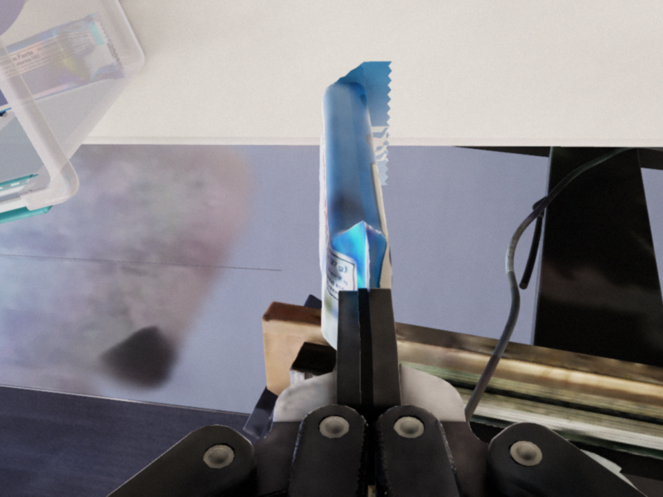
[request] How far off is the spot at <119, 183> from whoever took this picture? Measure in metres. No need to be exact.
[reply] 1.6 m
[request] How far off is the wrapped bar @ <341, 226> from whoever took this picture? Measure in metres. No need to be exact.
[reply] 0.2 m
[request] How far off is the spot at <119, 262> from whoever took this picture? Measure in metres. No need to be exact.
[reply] 1.8 m
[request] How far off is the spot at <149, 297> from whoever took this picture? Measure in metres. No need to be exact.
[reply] 1.8 m
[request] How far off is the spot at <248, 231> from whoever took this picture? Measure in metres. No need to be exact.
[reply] 1.6 m
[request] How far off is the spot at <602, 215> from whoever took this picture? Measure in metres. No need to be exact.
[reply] 0.9 m
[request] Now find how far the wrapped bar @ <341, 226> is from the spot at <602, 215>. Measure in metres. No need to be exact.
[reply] 0.8 m
